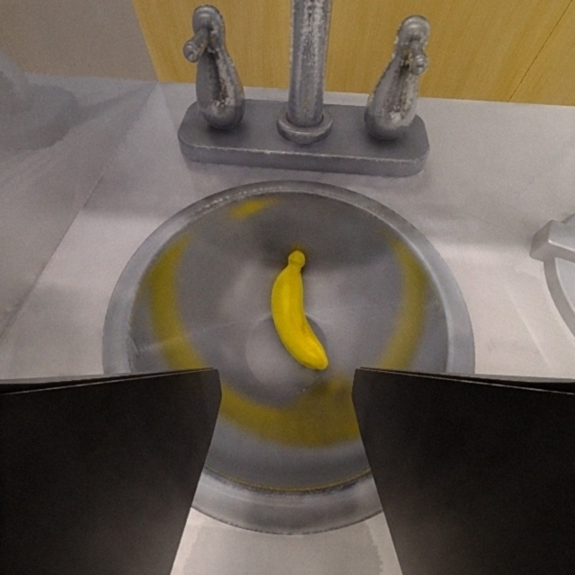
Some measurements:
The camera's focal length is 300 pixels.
### what is distance of the tap spout seen at x=307, y=55 to the camera
Give it in millimeters. Return JSON.
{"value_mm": 140}

### How do the spot at pixel x=225, y=211 and the spot at pixel x=383, y=417 compare, which is closer to the camera? Return JSON.
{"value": "spot at pixel x=383, y=417"}

### How far away does the yellow banana seen at x=290, y=314 sit from the point where this was shot, in millimeters? Return JSON.
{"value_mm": 175}

### What's the camera's distance to the tap knob seen at x=216, y=83, in millimeters? Return JSON.
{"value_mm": 156}

### Looking at this photo, is the spot at pixel x=391, y=361 or the spot at pixel x=342, y=83 farther from where the picture was taken? Return JSON.
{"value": "spot at pixel x=342, y=83"}

### Depth difference? the spot at pixel x=107, y=221 vs. the spot at pixel x=249, y=481. Give it in millimeters. Return JSON.
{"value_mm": 55}

